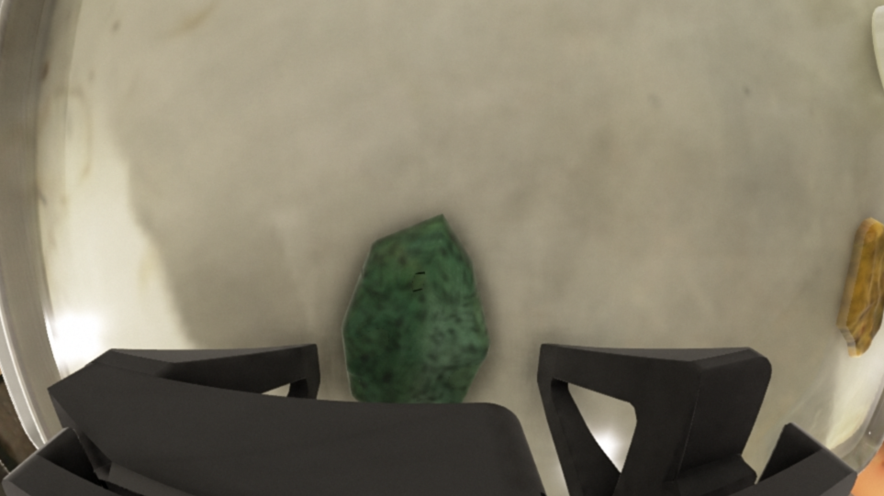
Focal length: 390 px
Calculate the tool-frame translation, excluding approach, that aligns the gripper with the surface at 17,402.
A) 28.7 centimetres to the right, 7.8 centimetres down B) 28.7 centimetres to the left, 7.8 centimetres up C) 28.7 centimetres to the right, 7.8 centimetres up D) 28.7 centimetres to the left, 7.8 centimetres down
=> D
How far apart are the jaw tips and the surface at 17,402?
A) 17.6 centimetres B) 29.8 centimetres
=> B
